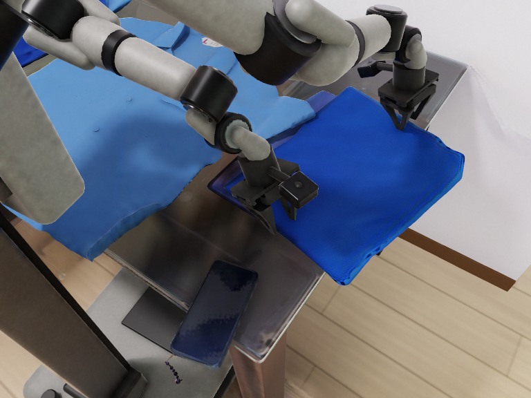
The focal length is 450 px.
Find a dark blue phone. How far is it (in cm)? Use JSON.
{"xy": [203, 316], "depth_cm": 68.8}
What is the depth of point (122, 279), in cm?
139.3
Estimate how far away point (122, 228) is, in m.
0.78
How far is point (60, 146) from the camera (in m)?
0.62
